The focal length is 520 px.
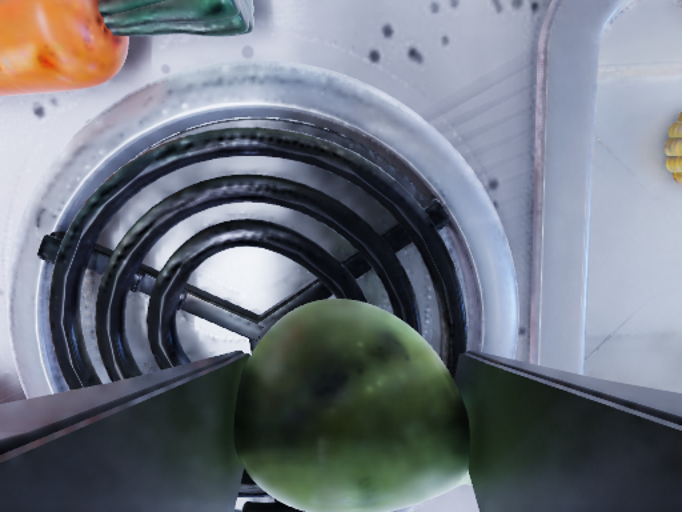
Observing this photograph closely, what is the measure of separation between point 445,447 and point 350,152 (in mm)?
68

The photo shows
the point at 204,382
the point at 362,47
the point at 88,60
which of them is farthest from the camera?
the point at 362,47

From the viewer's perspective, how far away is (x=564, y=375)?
0.190 feet

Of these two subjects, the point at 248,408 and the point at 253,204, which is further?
the point at 253,204

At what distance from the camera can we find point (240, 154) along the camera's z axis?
119 millimetres

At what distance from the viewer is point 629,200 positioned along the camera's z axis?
205 mm

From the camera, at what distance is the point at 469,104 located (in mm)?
134

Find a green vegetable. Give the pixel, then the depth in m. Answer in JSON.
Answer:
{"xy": [390, 423], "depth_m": 0.069}

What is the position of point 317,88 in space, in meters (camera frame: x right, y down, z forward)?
(-0.006, -0.040, 0.123)

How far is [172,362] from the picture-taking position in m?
0.127

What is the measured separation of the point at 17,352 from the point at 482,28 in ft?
0.478

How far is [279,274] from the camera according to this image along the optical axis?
135mm

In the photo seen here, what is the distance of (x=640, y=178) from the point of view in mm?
203

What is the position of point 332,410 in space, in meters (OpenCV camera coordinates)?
(-0.001, 0.020, 0.068)

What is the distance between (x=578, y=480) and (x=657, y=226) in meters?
0.191

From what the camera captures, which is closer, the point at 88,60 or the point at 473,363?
the point at 473,363

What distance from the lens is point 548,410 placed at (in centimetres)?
5.5

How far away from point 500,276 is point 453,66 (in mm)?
55
